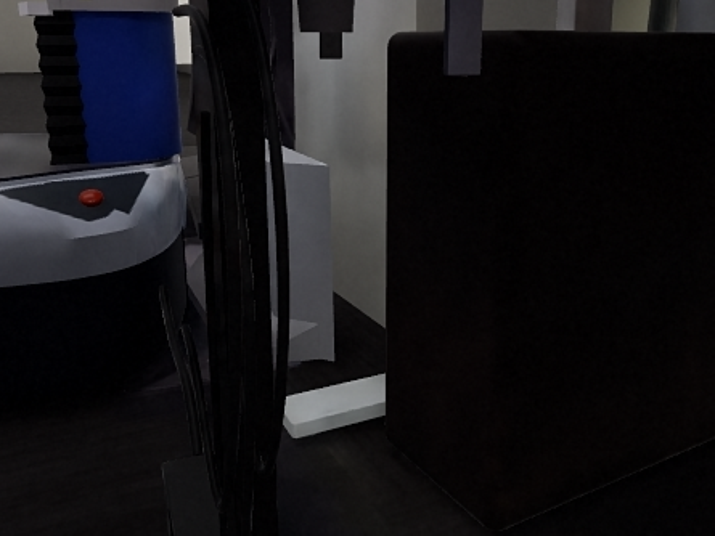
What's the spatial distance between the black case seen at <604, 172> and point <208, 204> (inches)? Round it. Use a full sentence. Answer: The black case seen at <604, 172> and point <208, 204> are 19 inches apart.
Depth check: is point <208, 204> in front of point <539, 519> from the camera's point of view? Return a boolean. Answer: true
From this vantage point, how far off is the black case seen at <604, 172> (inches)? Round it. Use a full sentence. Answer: In this image, the depth of the black case seen at <604, 172> is roughly 29 inches.
